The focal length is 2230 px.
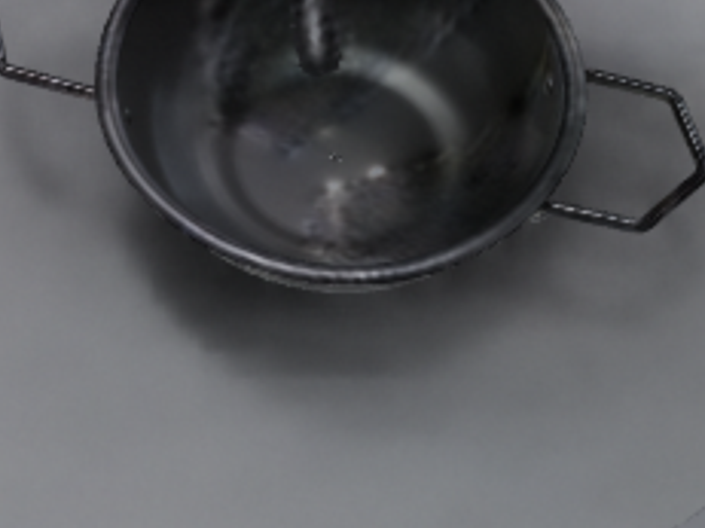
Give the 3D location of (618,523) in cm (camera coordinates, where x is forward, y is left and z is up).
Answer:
(43.1, -5.1, -5.0)

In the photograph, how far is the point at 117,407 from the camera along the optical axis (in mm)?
440

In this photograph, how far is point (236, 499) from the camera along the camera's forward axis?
430 mm

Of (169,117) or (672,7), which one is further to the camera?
(672,7)

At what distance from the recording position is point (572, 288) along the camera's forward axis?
1.508ft

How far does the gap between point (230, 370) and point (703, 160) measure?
103 mm

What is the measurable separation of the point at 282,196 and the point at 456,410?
61 millimetres

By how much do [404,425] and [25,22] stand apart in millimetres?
129

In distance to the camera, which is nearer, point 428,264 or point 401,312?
point 428,264

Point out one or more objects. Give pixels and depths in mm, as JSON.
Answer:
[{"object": "silver metal bowl", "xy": [343, 148], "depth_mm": 475}]

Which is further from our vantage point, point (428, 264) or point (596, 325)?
point (596, 325)

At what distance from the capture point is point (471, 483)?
434 millimetres

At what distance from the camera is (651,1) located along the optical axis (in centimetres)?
50.2

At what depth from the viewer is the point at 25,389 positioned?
0.442 meters

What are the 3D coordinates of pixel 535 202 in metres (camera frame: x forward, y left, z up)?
(0.435, -0.036, 0.012)

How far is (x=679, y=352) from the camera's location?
452 millimetres

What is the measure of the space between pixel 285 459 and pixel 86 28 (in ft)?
0.378

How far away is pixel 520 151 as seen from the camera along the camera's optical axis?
18.34 inches
